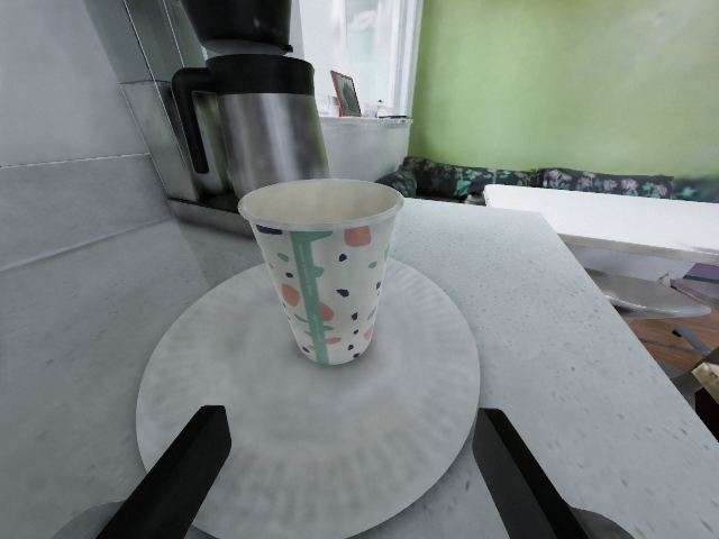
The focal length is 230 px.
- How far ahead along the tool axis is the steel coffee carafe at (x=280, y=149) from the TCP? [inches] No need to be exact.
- approx. 10 in
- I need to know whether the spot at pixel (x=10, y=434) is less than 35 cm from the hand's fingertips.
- yes
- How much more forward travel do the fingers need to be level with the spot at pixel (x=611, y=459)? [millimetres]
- approx. 10 mm
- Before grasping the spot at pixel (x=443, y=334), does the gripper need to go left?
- no
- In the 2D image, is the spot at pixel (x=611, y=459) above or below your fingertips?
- below
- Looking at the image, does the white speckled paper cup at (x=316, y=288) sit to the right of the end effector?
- no
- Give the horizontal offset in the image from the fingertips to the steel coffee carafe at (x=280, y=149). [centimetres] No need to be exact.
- left: 10 cm
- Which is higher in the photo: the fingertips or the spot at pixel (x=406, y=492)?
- the fingertips
